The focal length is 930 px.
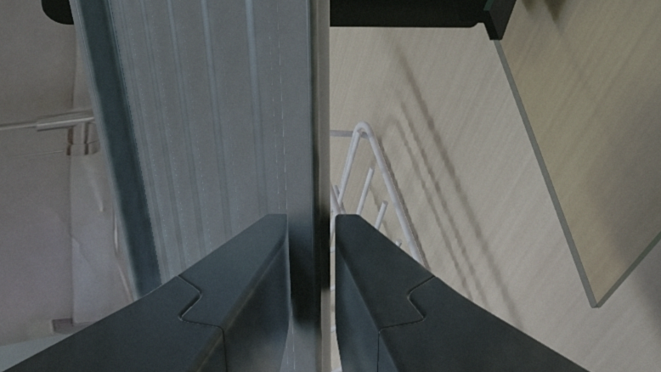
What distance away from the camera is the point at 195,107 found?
0.191 m

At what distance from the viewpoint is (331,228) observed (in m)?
0.621

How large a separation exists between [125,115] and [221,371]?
18.1cm

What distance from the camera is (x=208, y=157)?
194mm

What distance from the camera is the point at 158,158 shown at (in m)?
0.244

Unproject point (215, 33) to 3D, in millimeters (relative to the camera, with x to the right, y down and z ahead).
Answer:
(-20, -27, 165)

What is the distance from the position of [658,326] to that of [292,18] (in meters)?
0.245

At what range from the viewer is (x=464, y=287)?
0.463 meters

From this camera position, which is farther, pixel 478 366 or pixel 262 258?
pixel 262 258

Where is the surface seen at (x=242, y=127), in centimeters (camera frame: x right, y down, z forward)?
(-1.6, -1.0, 16.4)

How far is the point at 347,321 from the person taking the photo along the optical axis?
12.9 centimetres

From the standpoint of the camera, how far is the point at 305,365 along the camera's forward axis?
0.148 meters

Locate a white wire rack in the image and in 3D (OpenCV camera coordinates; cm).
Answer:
[337,196], at (0.5, 0.7, 58.5)

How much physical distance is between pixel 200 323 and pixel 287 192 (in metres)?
0.031

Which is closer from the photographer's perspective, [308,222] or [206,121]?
[308,222]

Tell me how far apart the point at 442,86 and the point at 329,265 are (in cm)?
34.0

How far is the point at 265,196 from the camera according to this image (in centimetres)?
16.7

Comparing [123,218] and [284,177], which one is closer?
[284,177]
